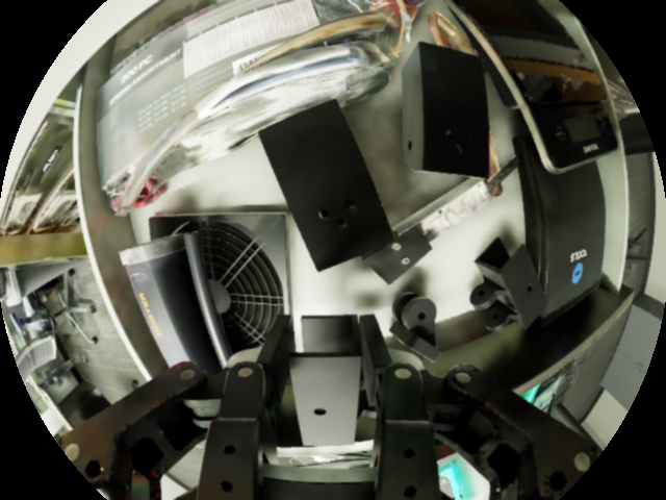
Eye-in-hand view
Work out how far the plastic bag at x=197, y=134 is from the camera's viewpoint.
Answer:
11.1 cm
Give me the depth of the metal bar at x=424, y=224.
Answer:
14.8 cm
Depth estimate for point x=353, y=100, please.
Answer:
13.5 cm
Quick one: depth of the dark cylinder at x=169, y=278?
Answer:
12.0 cm
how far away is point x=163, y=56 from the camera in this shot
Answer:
9.8 cm
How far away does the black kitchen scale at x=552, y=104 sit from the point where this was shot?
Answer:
9.7 cm
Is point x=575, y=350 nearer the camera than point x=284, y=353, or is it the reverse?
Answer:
point x=284, y=353
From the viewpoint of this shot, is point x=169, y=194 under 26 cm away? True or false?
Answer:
true
